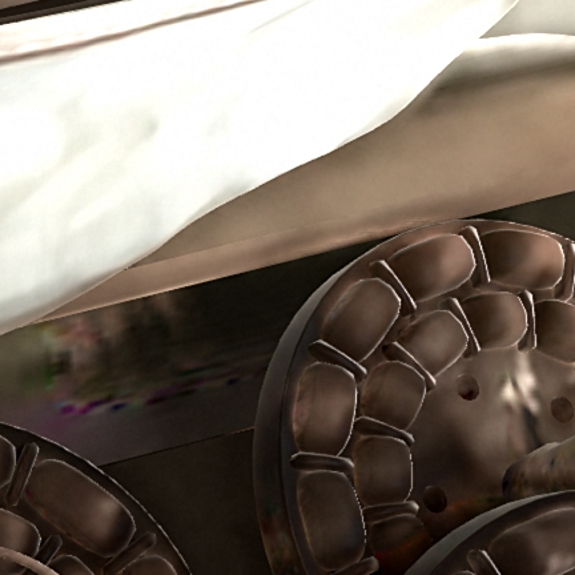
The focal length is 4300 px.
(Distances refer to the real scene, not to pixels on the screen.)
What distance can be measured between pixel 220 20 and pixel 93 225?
7.5 cm

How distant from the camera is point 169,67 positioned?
94.4cm

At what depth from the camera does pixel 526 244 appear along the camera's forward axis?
1.028 metres

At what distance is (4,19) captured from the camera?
90.3cm

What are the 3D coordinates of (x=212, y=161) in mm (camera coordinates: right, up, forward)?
(-17, 29, 993)

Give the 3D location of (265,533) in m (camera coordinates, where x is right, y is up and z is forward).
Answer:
(-0.005, -0.056, 0.986)

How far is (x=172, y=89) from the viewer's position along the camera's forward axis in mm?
960

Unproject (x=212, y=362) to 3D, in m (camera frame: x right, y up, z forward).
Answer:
(-0.023, -0.023, 1.341)

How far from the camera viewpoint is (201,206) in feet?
3.306

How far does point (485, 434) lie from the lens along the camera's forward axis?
3.325 ft

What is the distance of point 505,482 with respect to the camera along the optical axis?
1010 mm

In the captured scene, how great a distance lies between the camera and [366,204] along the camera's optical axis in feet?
3.363

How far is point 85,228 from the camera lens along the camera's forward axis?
3.186ft

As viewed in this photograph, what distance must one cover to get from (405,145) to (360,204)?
2.0 cm

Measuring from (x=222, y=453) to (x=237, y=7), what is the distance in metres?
0.193

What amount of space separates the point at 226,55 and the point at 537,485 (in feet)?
0.420
